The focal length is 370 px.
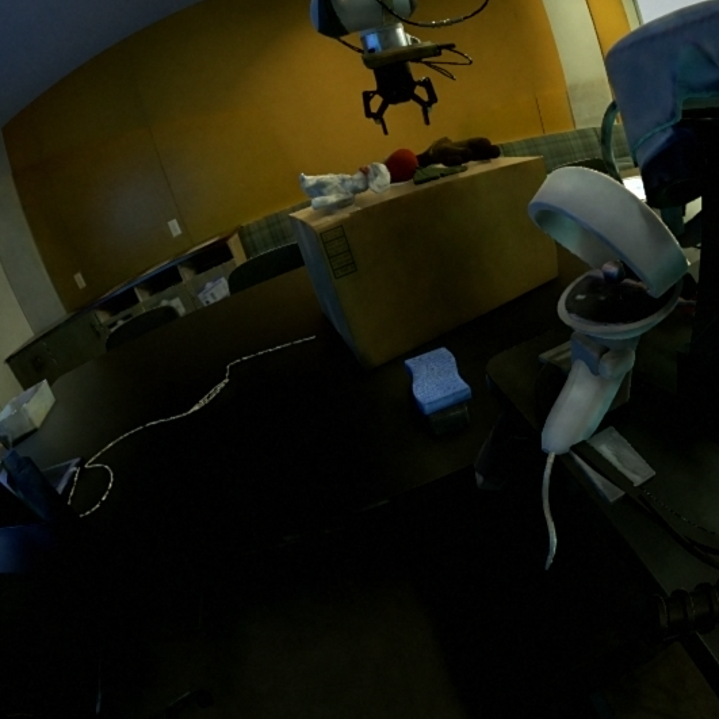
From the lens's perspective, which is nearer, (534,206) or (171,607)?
(534,206)

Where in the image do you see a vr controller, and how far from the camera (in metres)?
[614,214], 0.118 metres

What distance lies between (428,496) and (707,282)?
0.36 meters

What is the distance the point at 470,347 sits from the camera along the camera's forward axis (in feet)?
1.99

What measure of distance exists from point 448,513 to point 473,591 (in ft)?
0.96

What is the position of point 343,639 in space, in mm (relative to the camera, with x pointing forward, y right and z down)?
(865, -63, 803)

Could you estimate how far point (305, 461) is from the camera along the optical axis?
0.51 meters

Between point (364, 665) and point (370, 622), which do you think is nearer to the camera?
point (364, 665)

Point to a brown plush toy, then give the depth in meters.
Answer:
(444, 145), 0.704 meters

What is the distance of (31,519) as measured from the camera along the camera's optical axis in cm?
51.1

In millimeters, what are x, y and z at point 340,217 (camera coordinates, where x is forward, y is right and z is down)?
(529, -30, -211)

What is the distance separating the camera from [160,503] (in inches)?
20.29

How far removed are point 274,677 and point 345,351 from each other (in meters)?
0.97

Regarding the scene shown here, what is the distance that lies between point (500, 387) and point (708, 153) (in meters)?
0.22

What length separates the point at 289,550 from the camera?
1.20 metres

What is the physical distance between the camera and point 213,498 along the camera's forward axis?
1.620ft

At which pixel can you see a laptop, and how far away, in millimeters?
[7,503], 477 millimeters

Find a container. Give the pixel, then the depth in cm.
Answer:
[39,398], 106.4 cm

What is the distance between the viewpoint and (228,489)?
1.650 feet

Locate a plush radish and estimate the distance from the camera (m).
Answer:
(398, 165), 0.656 m

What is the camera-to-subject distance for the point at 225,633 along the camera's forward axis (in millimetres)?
952

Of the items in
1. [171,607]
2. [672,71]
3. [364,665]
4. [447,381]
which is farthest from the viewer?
[171,607]
